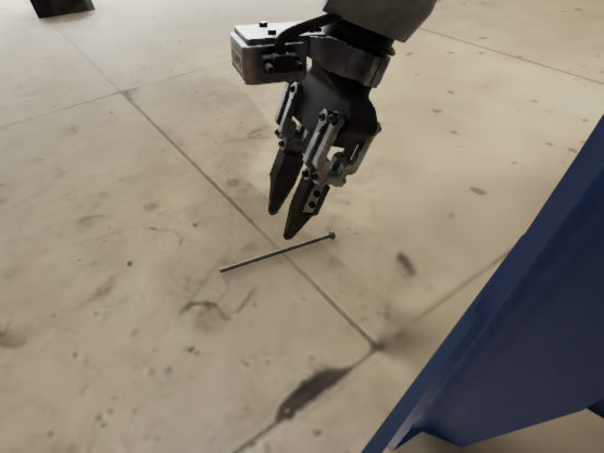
Point (364,108) has a depth from the camera of 28.8 centimeters.
Given point (499,366) and the long metal fastener at (331,234), the farther one from the lens is the long metal fastener at (331,234).
Point (347,161) and point (505,340) differ in depth, and the closer of them is point (505,340).
Point (291,89) is more remote from the camera than point (580,166) by 25.6 centimeters.
Point (517,422) appears at a camera distance of 20.7 centimeters.
